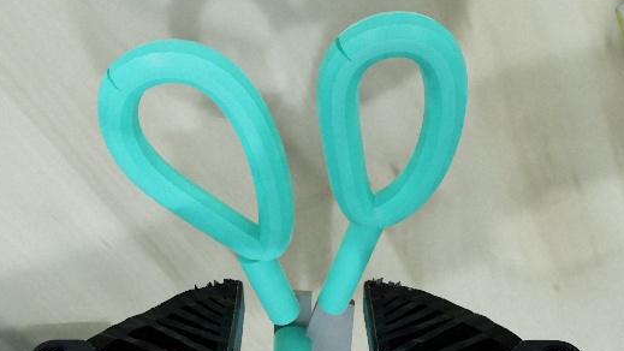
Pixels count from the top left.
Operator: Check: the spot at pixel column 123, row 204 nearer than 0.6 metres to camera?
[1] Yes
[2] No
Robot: [1]
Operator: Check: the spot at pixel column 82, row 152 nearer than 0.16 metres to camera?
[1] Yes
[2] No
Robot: [2]
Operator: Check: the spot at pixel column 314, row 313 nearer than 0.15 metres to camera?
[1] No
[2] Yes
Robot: [1]
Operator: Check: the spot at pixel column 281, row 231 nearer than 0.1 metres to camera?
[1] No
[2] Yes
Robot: [1]
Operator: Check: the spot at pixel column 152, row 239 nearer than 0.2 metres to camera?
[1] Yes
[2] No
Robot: [2]
